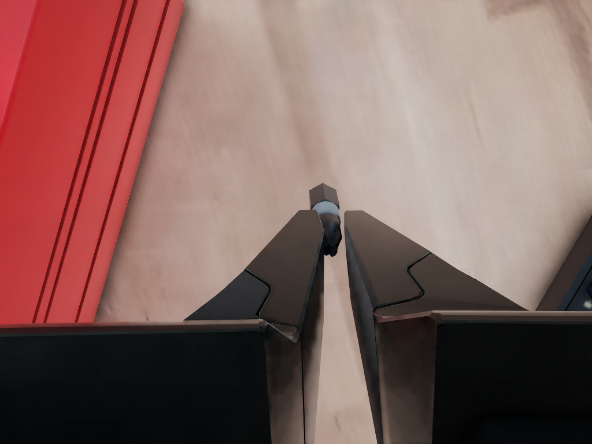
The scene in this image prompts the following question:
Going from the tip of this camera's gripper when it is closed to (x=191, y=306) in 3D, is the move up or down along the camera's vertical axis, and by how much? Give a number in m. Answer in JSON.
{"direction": "down", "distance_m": 0.033}

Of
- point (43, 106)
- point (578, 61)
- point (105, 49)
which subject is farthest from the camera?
point (578, 61)

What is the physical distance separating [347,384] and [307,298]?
162 mm

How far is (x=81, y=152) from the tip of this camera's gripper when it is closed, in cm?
9.2

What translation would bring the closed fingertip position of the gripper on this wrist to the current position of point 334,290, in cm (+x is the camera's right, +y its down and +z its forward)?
(0.9, 2.5, 10.5)

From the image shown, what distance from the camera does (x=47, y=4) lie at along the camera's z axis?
120mm

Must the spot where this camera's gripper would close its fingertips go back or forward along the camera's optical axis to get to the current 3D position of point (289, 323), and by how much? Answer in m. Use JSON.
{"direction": "back", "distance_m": 0.051}

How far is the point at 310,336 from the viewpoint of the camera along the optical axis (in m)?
0.07

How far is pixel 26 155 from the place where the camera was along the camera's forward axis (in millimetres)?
130

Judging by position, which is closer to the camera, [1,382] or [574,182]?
[1,382]

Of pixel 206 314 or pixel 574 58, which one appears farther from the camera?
pixel 574 58

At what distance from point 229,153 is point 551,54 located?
13.5 centimetres

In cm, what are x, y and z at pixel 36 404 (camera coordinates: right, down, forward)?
(-1.9, 1.4, 3.8)

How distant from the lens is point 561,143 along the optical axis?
20.5cm

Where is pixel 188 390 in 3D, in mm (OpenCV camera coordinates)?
(-8, 12, 37)

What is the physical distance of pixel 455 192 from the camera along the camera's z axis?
0.686 ft

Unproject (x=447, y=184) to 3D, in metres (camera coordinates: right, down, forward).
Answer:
(0.062, -0.015, 0.209)

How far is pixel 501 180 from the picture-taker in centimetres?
20.7

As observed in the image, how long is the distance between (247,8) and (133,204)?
96mm

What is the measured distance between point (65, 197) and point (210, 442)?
0.451 ft

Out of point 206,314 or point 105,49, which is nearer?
point 206,314

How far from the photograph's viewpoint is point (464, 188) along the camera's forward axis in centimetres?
20.9

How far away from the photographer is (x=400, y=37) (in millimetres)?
208

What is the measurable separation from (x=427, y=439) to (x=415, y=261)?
0.113 ft

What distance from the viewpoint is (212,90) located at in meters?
0.22

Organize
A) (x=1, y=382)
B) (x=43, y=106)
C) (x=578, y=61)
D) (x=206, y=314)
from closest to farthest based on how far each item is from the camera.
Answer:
(x=1, y=382) < (x=206, y=314) < (x=43, y=106) < (x=578, y=61)

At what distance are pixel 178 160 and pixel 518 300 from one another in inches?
5.99
